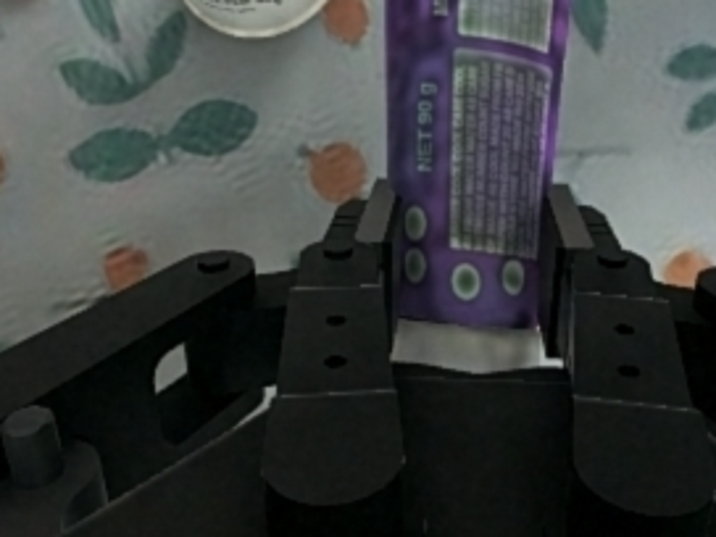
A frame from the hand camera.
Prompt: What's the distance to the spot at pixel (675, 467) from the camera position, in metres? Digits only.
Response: 0.061

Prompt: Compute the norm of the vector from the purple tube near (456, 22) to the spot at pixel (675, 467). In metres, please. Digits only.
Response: 0.102

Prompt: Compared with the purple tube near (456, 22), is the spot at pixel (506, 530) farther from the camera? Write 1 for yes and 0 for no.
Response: 0

